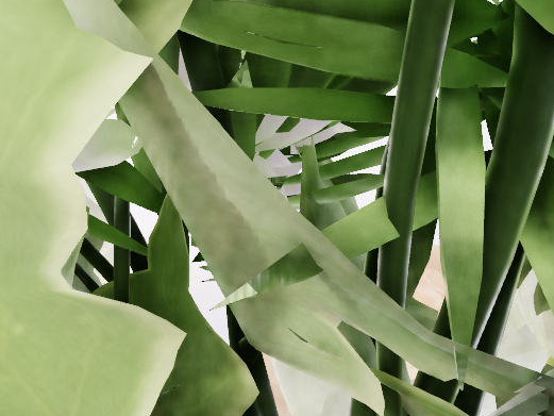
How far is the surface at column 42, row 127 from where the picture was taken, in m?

0.022

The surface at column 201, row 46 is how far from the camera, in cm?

3.8

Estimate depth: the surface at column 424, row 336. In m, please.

0.019

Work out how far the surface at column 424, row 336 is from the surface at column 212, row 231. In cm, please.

1.4

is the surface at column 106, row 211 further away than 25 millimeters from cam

Yes

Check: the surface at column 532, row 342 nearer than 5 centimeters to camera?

No

